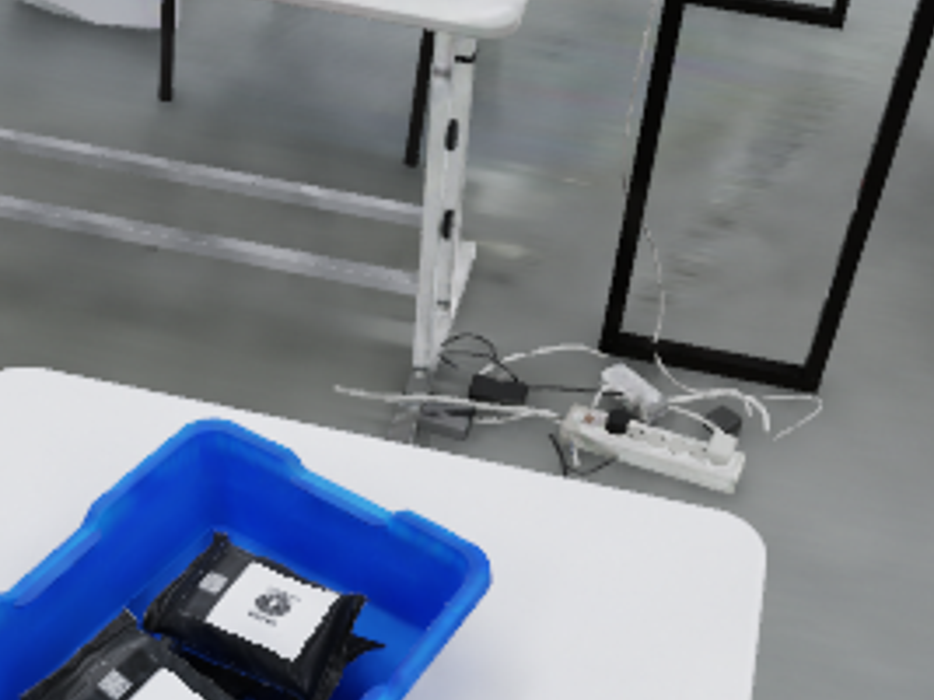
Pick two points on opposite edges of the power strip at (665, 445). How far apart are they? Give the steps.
True span ≈ 26.0 cm
Opposite edges: (567, 415), (741, 468)
Span in the image = sqrt((741 - 567)^2 + (468 - 415)^2) = 182 px
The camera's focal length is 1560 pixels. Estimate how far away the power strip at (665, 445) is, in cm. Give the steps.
Distance from the camera = focal length * true span / span in the image = 1560 * 26.0 / 182 = 222.9 cm
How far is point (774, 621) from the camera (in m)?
2.08
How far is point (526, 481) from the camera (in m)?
1.14
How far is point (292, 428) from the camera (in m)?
1.15
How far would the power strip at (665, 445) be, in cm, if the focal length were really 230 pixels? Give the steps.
Distance from the camera = focal length * true span / span in the image = 230 * 26.0 / 182 = 32.9 cm
